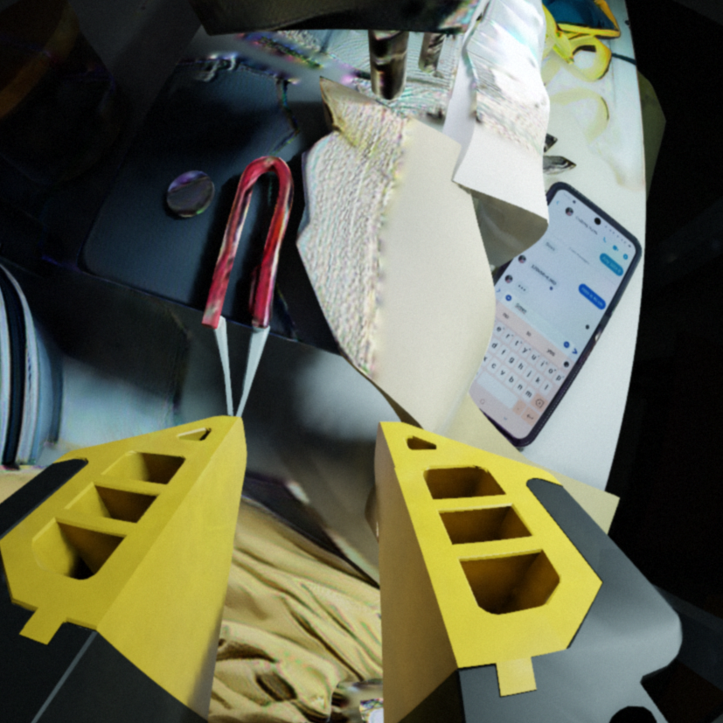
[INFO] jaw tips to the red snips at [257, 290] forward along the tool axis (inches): 2.8
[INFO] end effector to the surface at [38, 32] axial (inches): 8.1
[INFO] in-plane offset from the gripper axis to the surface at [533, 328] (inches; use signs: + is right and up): (+4.8, -2.4)
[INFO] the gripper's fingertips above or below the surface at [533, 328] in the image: below
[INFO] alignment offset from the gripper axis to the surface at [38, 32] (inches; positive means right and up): (-7.5, +4.5)
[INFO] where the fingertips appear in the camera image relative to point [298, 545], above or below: above
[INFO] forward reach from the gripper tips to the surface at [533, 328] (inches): 5.6
